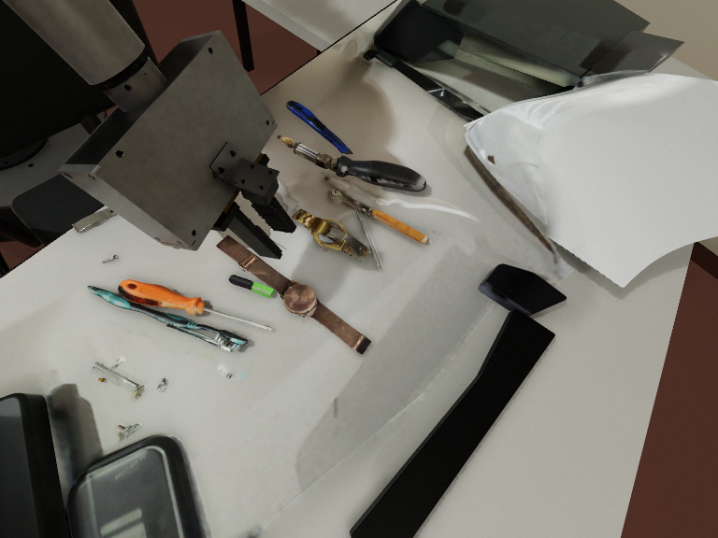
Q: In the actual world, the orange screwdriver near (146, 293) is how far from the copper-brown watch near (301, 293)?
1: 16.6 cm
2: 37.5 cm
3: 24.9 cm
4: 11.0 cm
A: 1
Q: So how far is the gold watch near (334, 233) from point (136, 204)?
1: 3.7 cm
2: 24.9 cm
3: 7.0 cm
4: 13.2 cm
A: 2
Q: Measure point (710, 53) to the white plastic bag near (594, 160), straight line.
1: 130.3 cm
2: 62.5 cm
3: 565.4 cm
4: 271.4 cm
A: 1
